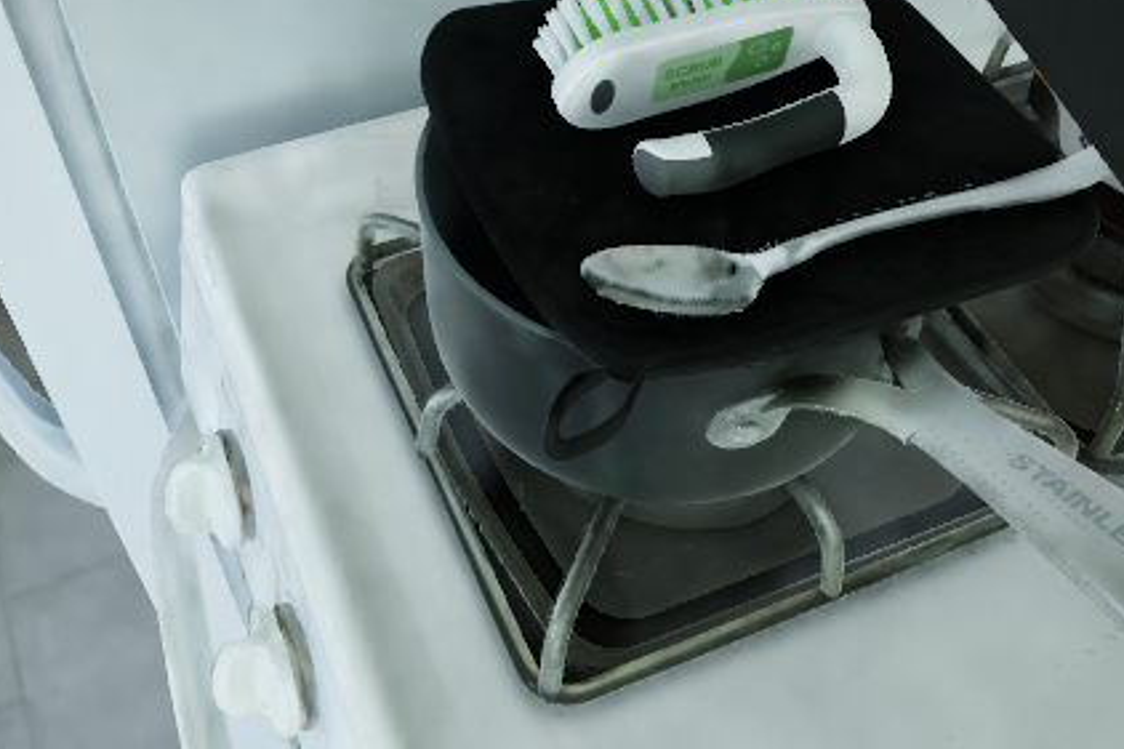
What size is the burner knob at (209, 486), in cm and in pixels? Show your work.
True span ≈ 4.6 cm
Edge pixels: (209, 427), (209, 533)
Apparent span = 533 − 427 = 106 px
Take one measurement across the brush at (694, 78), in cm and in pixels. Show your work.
True span ≈ 10.2 cm
Edge pixels: (559, 113), (873, 34)
Apparent span = √((873 − 559)² + (113 − 34)²) = 324 px
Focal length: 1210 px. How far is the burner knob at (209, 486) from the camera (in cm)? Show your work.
Distance from the camera = focal length × true span / apparent span = 1210 × 4.6 / 106 = 52.5 cm
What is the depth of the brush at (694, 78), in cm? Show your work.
Distance from the camera = focal length × true span / apparent span = 1210 × 10.2 / 324 = 38.1 cm
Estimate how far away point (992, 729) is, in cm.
38.9
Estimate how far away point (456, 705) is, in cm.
38.8
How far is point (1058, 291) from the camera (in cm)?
53.4
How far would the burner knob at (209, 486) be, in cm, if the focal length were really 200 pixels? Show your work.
Distance from the camera = focal length × true span / apparent span = 200 × 4.6 / 106 = 8.7 cm
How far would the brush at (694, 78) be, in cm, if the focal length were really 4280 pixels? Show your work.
Distance from the camera = focal length × true span / apparent span = 4280 × 10.2 / 324 = 134.7 cm
